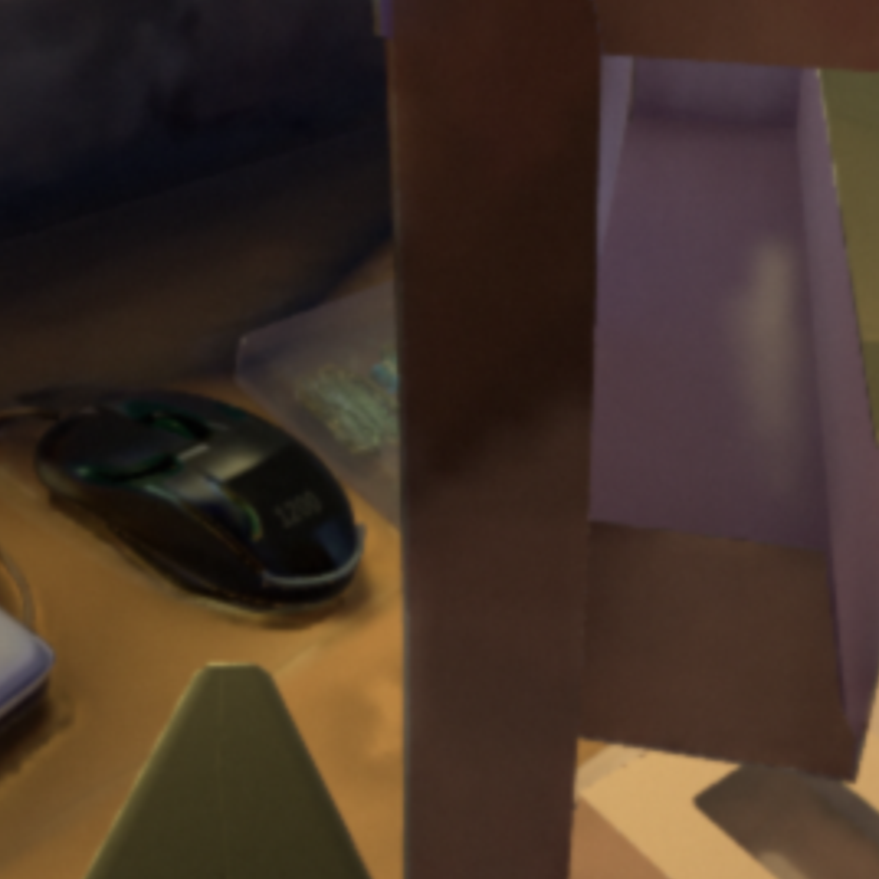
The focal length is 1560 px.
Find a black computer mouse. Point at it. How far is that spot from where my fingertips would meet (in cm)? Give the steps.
Where the fingertips would meet: pixel (233, 734), depth ≈ 10.8 cm
Black computer mouse: pixel (254, 480), depth ≈ 53.2 cm
Forward = object depth - fingertip depth = 53.2 - 10.8 = 42.4 cm
Right of the fingertips ≈ -1.3 cm
Down from the fingertips ≈ 5.4 cm
Distance = sqrt(forward^2 + right^2 + down^2) = sqrt(42.4^2 + (-1.3)^2 + 5.4^2) = 42.8 cm
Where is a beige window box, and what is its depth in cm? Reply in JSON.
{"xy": [634, 27], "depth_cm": 13.0}
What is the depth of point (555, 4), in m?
0.095
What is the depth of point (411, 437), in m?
0.110
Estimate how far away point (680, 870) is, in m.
0.409
